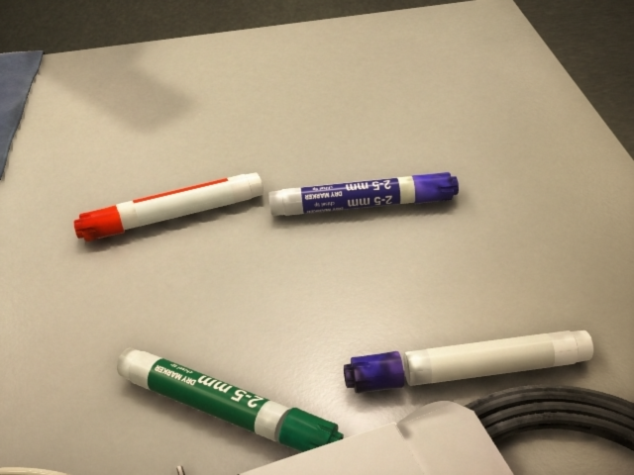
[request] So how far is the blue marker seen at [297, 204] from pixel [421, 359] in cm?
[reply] 14.2
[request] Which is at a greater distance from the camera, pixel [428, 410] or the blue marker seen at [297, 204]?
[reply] blue marker seen at [297, 204]
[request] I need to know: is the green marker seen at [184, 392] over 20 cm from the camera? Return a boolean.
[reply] True
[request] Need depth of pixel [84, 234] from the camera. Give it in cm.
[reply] 44.1
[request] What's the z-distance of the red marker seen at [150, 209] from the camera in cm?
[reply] 44.9
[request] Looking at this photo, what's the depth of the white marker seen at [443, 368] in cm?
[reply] 35.3
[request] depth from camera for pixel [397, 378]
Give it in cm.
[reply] 35.2
